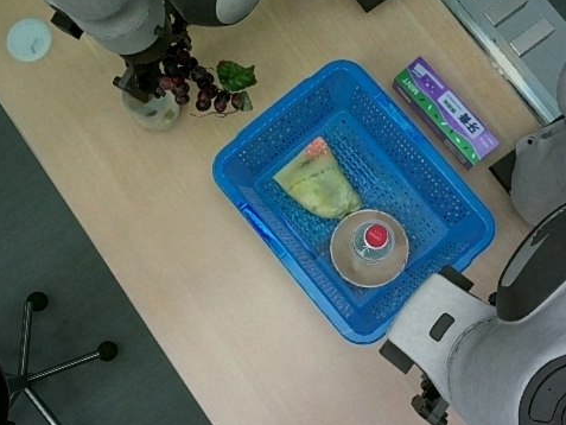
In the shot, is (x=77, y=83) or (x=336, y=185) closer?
(x=336, y=185)

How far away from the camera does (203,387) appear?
2.900ft

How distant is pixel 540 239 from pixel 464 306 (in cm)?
8.9

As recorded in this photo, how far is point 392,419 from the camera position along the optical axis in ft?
2.79

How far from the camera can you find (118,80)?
28.09 inches

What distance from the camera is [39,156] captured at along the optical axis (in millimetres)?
963

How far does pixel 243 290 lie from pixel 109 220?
0.25m

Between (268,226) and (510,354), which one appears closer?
(510,354)

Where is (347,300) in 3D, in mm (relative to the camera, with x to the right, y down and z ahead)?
(100, 138, 873)

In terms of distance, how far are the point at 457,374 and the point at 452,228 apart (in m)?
0.53

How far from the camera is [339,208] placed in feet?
2.89

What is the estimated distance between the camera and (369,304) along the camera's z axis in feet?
2.86

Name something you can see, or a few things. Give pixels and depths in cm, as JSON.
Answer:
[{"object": "round disc", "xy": [31, 33], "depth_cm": 99.4}, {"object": "blue basket", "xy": [476, 235], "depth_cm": 79.4}, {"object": "green bag", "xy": [332, 195], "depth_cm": 88.6}]

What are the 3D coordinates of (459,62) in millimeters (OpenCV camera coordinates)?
(294, -249, 921)

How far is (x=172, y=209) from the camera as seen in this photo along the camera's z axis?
3.050ft

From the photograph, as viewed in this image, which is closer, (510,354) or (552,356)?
(552,356)

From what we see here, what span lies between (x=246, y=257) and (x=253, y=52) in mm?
344

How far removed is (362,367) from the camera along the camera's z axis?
0.86 m
